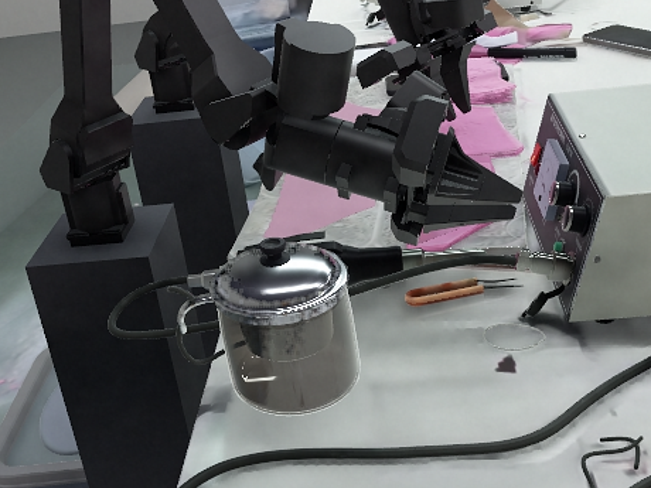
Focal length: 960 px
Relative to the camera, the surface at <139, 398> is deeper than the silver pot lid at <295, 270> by 40.6 centimetres.
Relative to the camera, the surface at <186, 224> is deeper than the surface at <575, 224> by 76.2 centimetres.
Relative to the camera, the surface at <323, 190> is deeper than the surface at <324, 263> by 37.8 centimetres.
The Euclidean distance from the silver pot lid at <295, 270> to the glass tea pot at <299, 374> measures 7.7 centimetres.
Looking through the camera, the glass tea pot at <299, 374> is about 71.6 centimetres away.
